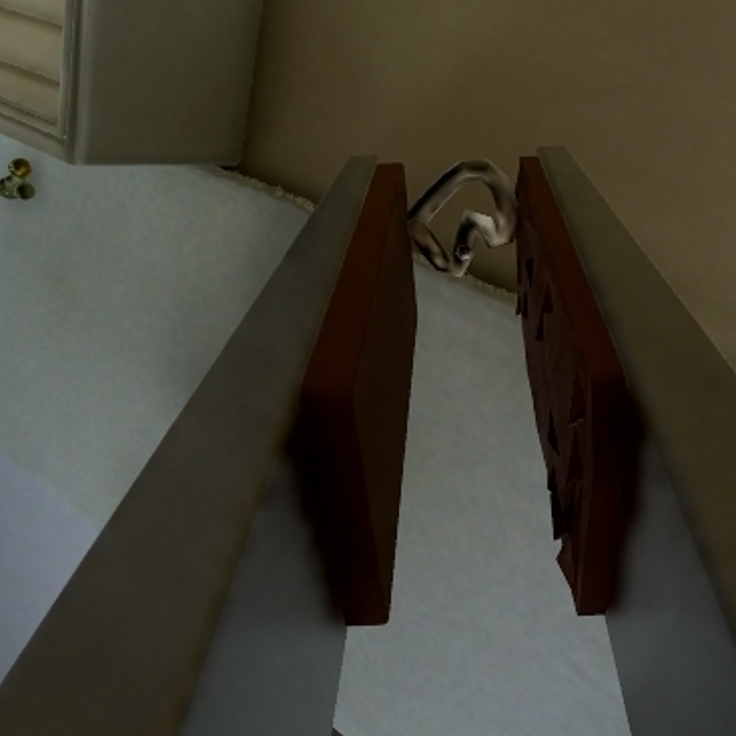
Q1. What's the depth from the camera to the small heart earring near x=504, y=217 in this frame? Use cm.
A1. Around 6.9 centimeters

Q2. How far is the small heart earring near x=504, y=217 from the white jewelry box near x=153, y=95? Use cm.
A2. Around 15.2 centimeters

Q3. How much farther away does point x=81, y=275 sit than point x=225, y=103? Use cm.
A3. Around 7.3 centimeters

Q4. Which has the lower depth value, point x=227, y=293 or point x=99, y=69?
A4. Point x=99, y=69

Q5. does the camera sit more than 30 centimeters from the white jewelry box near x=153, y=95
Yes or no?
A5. No

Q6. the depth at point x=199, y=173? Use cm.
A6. Around 22.0 centimeters

